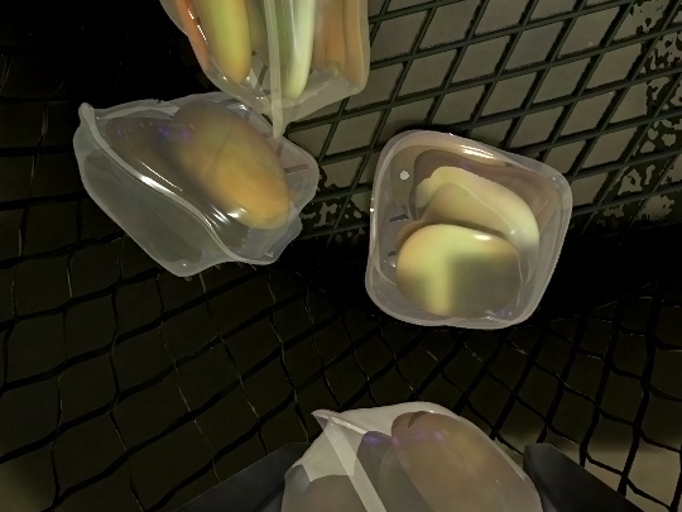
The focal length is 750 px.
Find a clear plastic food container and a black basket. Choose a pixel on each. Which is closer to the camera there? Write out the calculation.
Clear plastic food container: pixel (177, 173), depth ≈ 12.8 cm
Black basket: pixel (596, 296), depth ≈ 17.7 cm
Compare the depths: 12.8 < 17.7
Answer: clear plastic food container
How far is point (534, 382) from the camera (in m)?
0.195
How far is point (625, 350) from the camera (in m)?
0.190
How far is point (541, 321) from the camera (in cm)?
18.0
